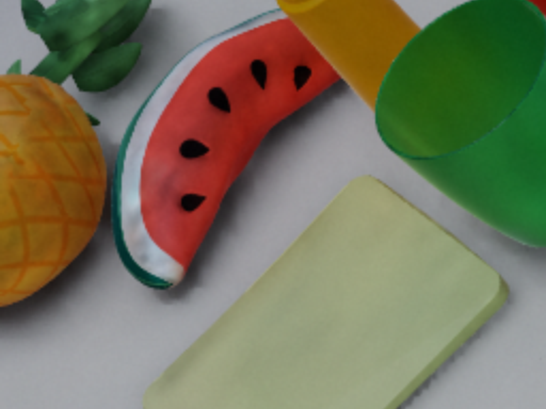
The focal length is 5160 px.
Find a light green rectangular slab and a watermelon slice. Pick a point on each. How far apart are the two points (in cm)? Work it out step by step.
Light green rectangular slab: at (335, 367), depth ≈ 200.2 cm
Watermelon slice: at (216, 116), depth ≈ 208.8 cm
Difference across the image ≈ 11.4 cm
Depth difference = 208.8 − 200.2 = 8.6 cm
Distance = √(difference across the image² + depth difference²) = √(11.4² + 8.6²) = 14.3 cm
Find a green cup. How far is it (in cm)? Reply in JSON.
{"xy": [534, 160], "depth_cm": 194.7}
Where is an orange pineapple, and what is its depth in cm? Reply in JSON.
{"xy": [62, 148], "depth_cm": 211.8}
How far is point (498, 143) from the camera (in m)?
1.933
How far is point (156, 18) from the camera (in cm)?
221.8
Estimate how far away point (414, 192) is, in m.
2.059
